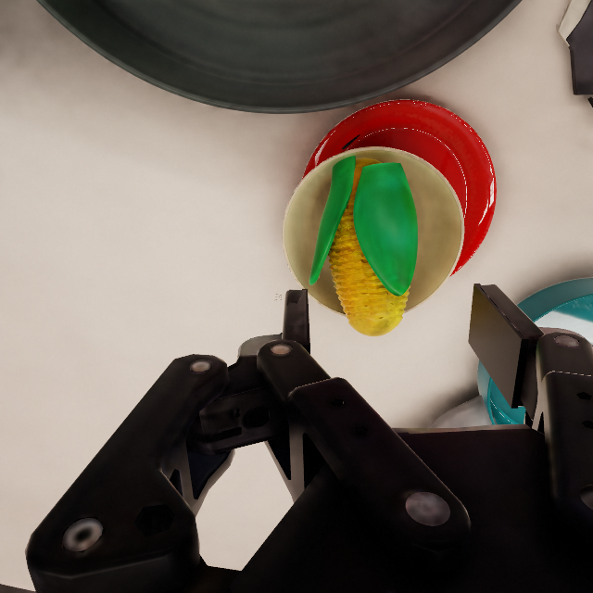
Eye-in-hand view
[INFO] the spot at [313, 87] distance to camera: 22 cm
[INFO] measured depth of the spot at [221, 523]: 35 cm
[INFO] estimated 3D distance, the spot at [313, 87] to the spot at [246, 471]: 23 cm
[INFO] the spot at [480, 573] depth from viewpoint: 7 cm
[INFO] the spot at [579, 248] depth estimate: 27 cm
